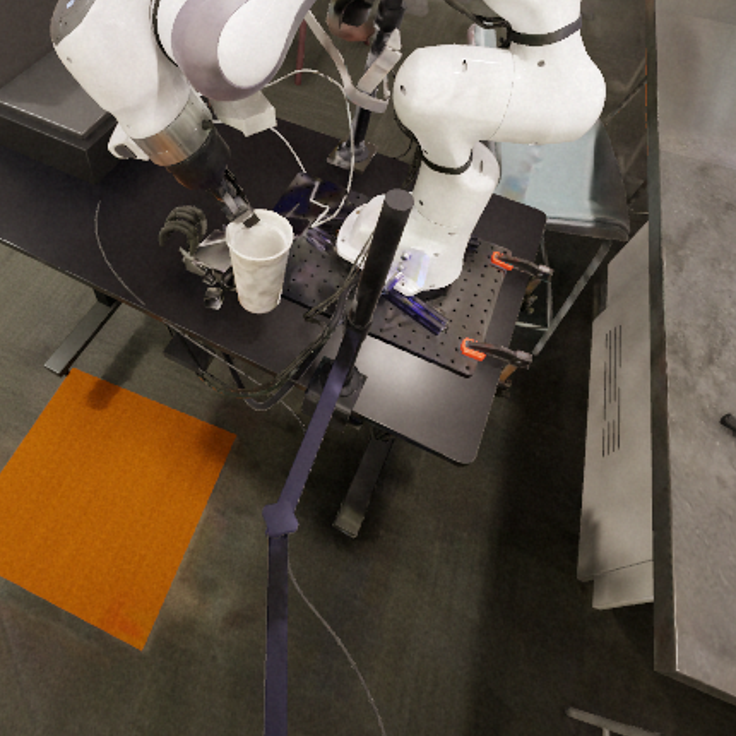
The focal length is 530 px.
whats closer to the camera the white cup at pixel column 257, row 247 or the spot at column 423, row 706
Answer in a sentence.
Of the white cup at pixel column 257, row 247 and the spot at column 423, row 706, the lower depth value goes to the white cup at pixel column 257, row 247.

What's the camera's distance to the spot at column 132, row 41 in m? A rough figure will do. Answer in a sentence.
Along the camera's viewing axis, the spot at column 132, row 41 is 0.4 meters out.

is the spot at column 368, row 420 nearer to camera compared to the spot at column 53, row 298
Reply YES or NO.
YES

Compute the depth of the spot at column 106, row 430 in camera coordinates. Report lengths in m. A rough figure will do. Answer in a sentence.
The spot at column 106, row 430 appears at a camera distance of 1.6 meters.

